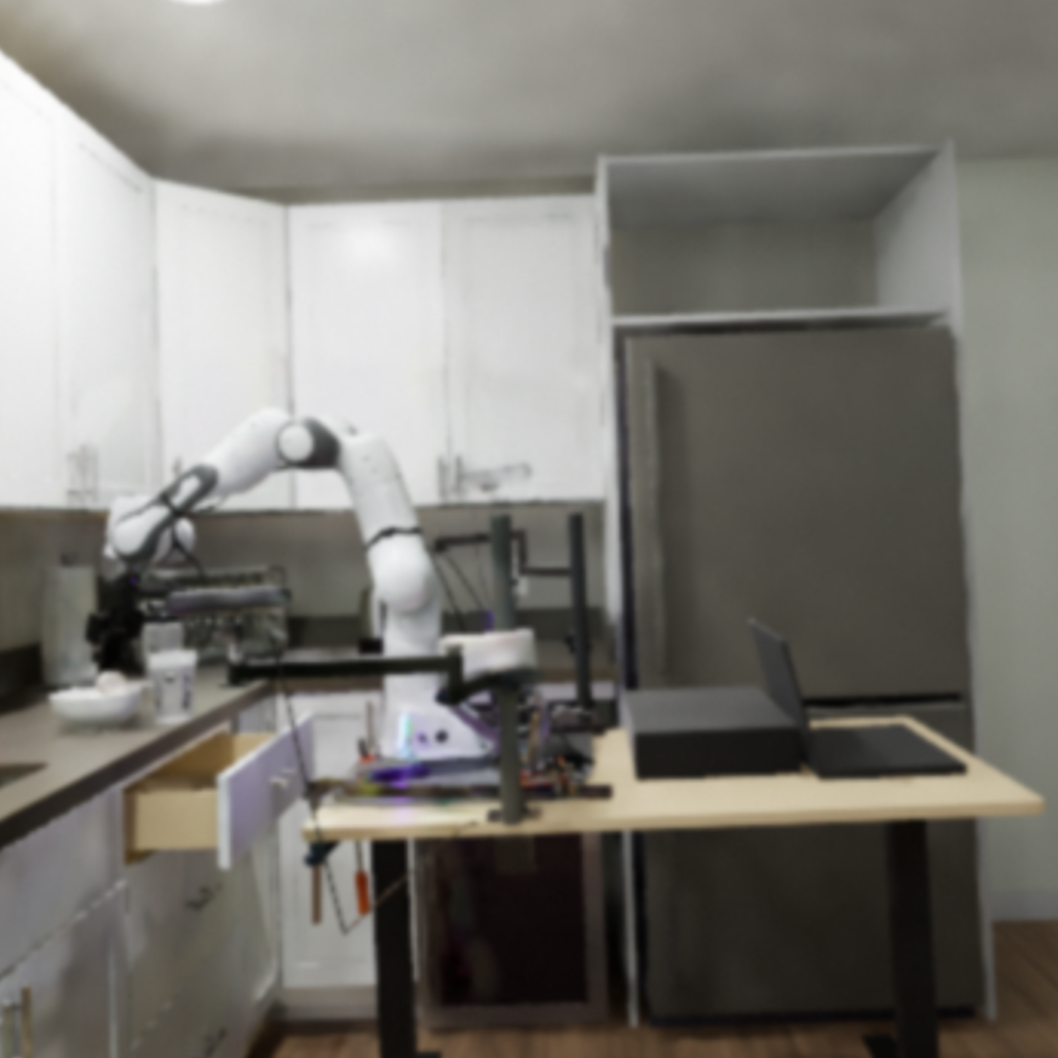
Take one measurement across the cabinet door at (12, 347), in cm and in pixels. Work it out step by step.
Physical span ~ 88.6 cm
Opposite edges: (12, 64), (12, 505)
Apparent span = 505 - 64 = 441 px
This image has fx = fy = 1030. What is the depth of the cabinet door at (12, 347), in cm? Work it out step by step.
Depth = focal length * physical span / apparent span = 1030 * 88.6 / 441 = 206.9 cm
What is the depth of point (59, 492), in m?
2.187
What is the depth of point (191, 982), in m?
2.032
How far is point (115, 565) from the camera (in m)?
2.096
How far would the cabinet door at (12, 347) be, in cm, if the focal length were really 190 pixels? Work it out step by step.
Depth = focal length * physical span / apparent span = 190 * 88.6 / 441 = 38.2 cm
